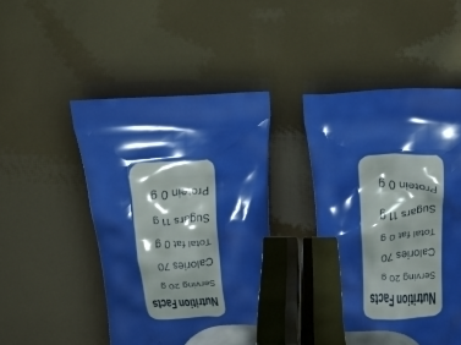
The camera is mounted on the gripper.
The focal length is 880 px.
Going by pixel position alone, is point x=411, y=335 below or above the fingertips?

Below

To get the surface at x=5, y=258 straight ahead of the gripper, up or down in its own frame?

Down

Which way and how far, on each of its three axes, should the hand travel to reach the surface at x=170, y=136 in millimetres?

Left 33 mm / up 7 mm / forward 57 mm

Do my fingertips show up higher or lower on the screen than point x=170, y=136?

Lower

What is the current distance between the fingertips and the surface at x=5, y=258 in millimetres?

Approximately 110 mm

